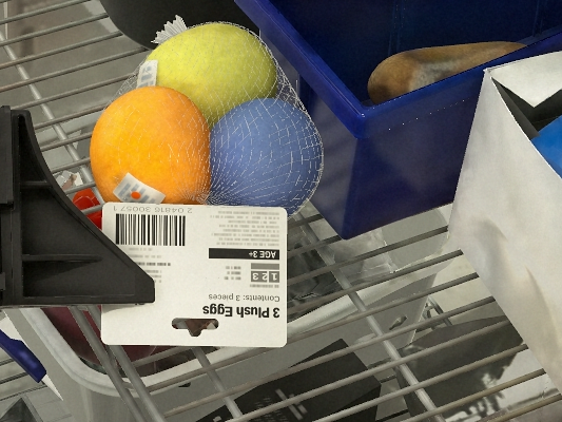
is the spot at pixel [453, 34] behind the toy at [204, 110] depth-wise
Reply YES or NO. YES
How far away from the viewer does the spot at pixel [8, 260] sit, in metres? 1.08
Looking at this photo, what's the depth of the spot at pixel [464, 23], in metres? 1.38
